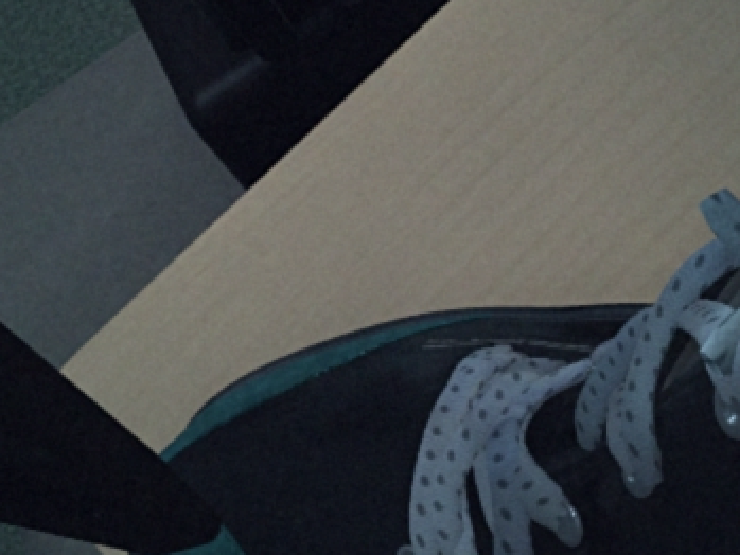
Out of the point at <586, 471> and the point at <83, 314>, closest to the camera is the point at <586, 471>.
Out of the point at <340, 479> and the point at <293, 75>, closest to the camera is the point at <340, 479>.
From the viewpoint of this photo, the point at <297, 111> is 107 cm away.
